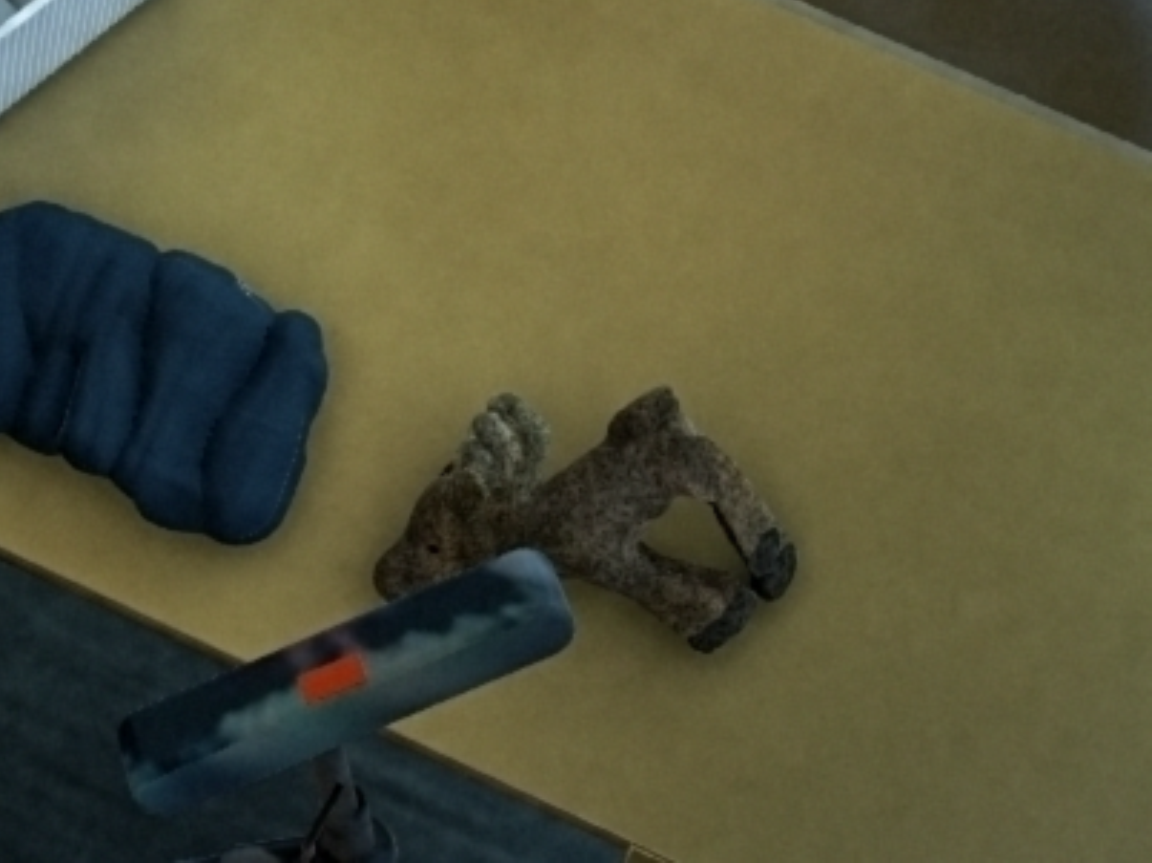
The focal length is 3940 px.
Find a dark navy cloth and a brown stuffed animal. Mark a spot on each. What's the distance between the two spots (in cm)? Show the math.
Dark navy cloth: pixel (55, 348), depth ~ 203.6 cm
Brown stuffed animal: pixel (577, 500), depth ~ 198.8 cm
Gap in the image plane ~ 27.3 cm
Depth gap = 203.6 - 198.8 = 4.8 cm
Total distance = sqrt(gap in the image plane**2 + depth gap**2) = sqrt(27.3**2 + 4.8**2) = 27.7 cm
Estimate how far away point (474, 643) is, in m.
1.436
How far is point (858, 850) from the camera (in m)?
1.994
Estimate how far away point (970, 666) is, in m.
2.022
